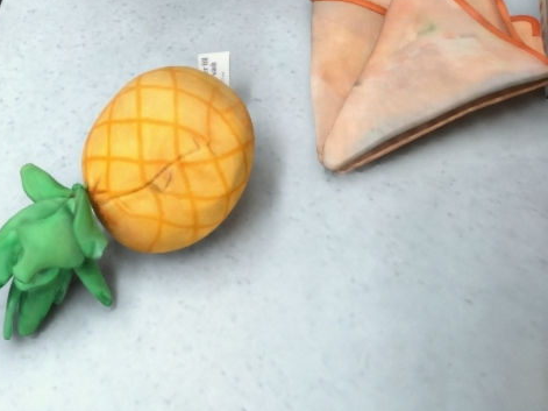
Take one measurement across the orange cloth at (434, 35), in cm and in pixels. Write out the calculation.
True size ~ 14.0 cm
Endpoints: (310, 91), (504, 5)
Size in pixels = sqrt((504 - 310)**2 + (91 - 5)**2) = 212 px
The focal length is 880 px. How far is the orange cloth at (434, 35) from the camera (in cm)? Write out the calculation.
Depth = focal length * true size / size in pixels = 880 * 14.0 / 212 = 58.1 cm
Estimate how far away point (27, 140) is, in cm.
52.9
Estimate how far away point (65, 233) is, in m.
0.42
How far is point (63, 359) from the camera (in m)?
0.44
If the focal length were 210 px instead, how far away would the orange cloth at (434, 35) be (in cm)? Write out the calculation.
Depth = focal length * true size / size in pixels = 210 * 14.0 / 212 = 13.9 cm
